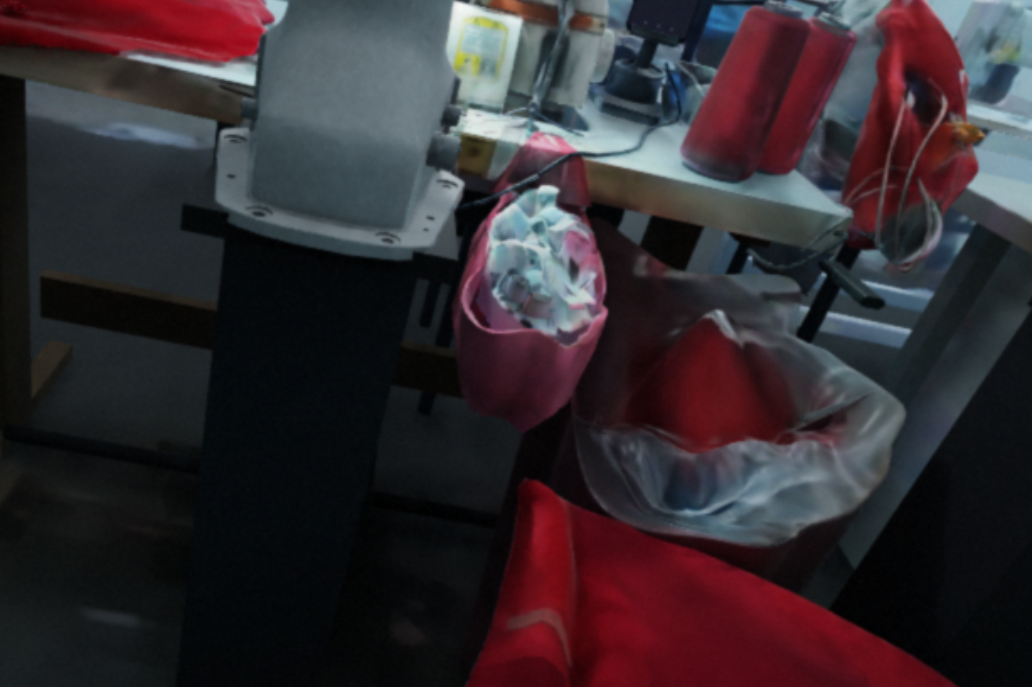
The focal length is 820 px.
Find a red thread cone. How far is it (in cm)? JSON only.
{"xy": [775, 44], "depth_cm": 79.5}
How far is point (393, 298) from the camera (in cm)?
60.4
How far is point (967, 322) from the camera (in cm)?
139.5
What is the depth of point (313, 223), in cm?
50.2
